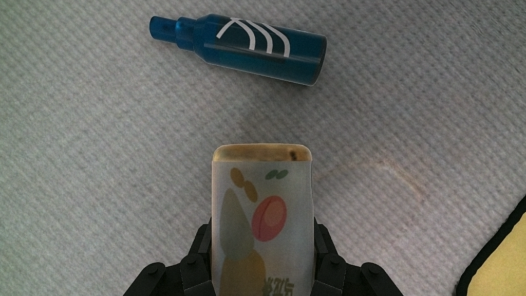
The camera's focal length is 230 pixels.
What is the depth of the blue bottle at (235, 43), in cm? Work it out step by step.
Physical size ≈ 14.7 cm
Edges: (149, 27), (323, 61)
Size in the image = √((323 - 149)² + (61 - 27)²) = 177 px
Distance = focal length · physical size / size in the image = 230 · 14.7 / 177 = 19.1 cm
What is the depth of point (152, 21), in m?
0.189
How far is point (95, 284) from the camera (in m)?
0.215
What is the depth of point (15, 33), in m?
0.220
